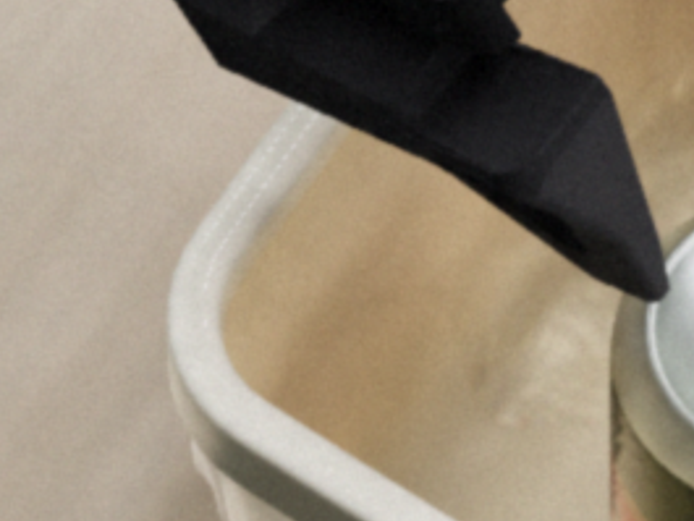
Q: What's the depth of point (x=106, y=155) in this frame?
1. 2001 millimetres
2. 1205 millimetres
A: 2
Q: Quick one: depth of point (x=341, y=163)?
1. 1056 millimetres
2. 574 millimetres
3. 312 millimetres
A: 1
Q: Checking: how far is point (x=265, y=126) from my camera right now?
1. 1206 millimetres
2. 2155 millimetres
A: 1
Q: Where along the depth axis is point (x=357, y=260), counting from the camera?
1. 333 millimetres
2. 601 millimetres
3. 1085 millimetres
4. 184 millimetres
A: 3
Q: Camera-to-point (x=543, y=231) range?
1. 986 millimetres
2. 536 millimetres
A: 1
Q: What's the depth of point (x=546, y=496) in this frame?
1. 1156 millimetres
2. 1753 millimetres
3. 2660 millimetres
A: 1
